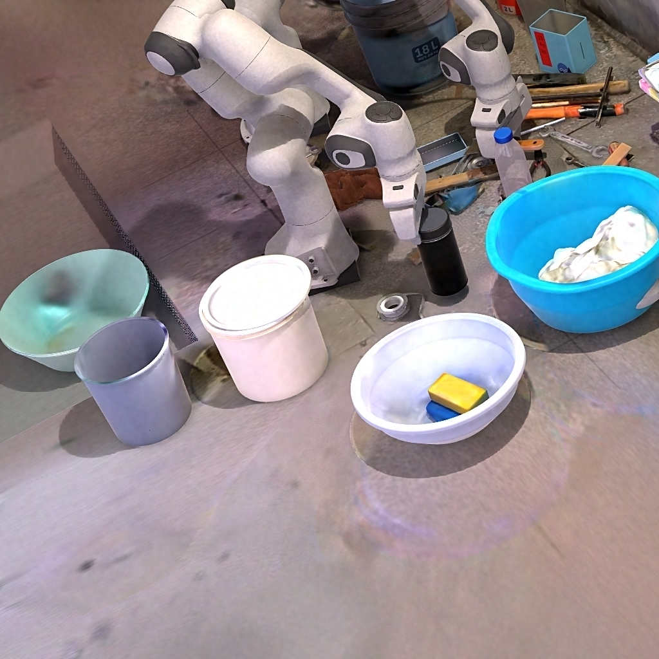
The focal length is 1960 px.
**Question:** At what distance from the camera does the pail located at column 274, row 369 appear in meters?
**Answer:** 3.92 metres.

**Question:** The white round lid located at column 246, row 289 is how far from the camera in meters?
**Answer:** 3.96 metres.

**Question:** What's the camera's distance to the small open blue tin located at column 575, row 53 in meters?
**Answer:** 4.50 metres.

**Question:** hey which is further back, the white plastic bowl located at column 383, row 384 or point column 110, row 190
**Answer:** Point column 110, row 190.

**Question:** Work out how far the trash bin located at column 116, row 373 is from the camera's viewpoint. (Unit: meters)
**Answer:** 4.06 metres.

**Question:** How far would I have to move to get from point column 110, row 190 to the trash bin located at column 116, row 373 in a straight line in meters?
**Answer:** 0.83 metres.

